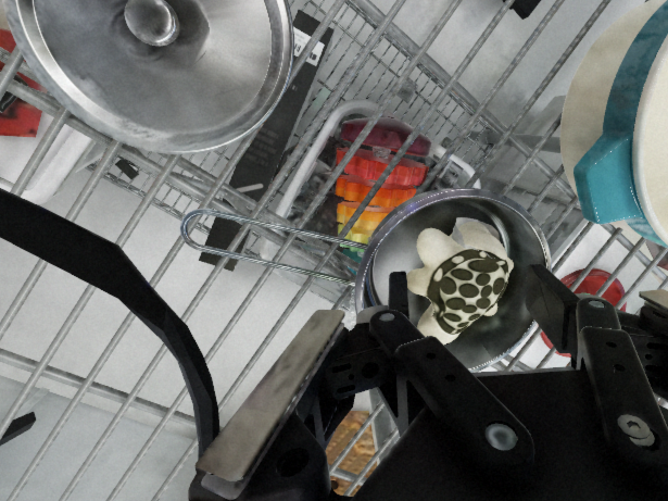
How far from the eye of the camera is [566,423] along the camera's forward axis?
2.72 inches

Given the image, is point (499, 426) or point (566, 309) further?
point (566, 309)

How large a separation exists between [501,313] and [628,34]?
14.8 centimetres

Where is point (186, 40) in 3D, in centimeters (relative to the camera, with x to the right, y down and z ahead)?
(-5.4, -8.3, 15.3)

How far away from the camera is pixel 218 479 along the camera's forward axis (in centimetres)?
7.4

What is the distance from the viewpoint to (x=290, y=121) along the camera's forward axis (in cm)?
60.6

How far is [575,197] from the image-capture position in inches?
7.03

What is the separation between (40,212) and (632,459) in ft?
0.32

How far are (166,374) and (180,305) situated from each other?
0.20 m

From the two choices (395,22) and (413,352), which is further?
(395,22)

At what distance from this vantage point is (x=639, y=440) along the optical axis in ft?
0.18

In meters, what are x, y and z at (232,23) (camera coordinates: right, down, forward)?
(-0.037, -0.092, 0.151)

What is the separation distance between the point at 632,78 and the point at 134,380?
1194mm

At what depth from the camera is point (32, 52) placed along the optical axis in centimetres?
15.7

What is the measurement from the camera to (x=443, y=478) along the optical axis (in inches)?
2.58

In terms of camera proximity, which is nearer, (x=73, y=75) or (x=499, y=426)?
(x=499, y=426)

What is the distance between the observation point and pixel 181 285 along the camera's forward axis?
987 mm
